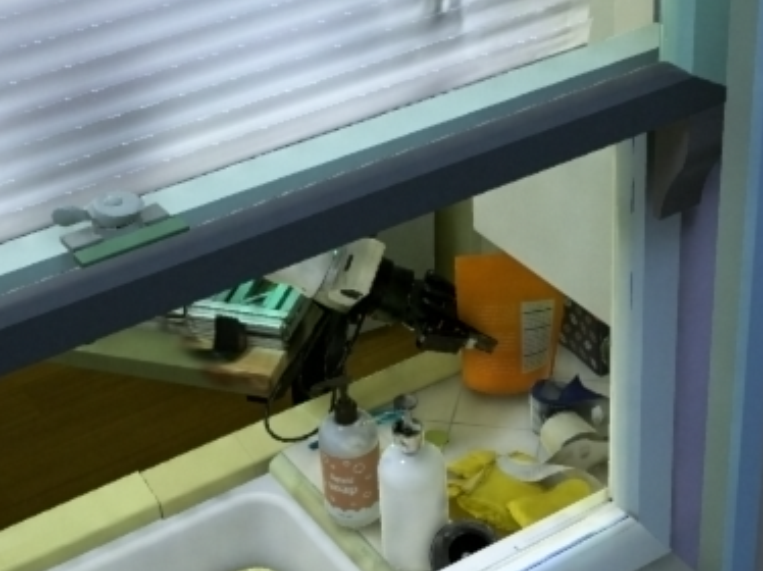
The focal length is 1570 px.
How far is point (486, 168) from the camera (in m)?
0.96
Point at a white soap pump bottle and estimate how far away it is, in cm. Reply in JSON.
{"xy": [407, 494], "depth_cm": 161.8}
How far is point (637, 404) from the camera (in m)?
1.20
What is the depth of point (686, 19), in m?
1.00
